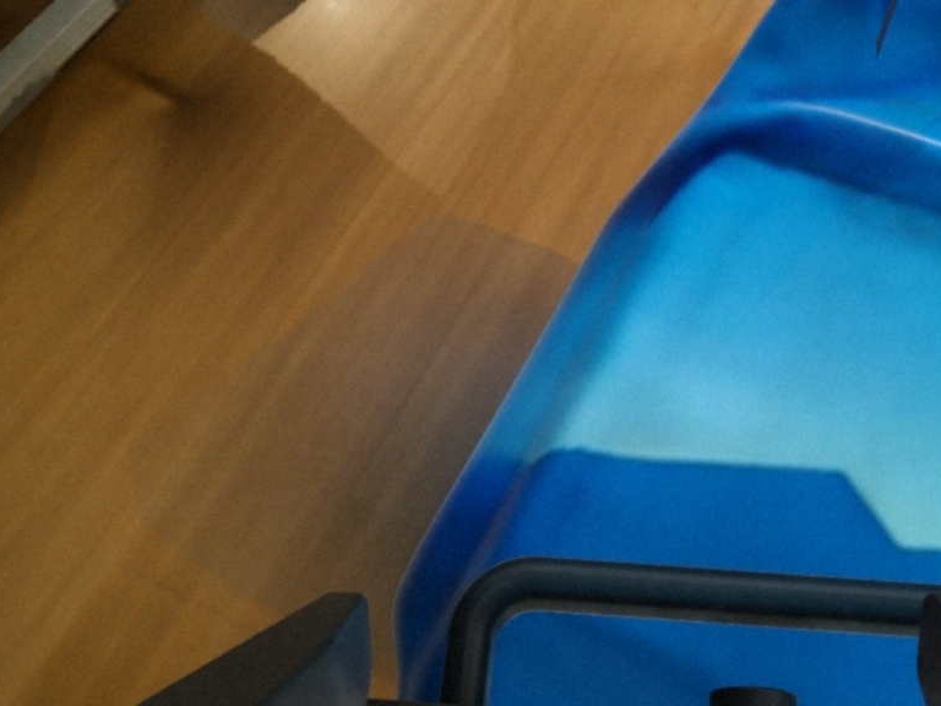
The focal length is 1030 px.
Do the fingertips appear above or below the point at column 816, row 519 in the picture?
below
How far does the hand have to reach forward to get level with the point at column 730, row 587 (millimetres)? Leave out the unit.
62
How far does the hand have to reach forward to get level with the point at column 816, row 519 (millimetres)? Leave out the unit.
226
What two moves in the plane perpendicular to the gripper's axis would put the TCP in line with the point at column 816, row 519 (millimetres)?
69 right, then 92 down
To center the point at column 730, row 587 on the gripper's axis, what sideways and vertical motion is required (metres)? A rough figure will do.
0.02 right, then 0.03 down
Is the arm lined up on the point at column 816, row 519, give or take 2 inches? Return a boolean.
false
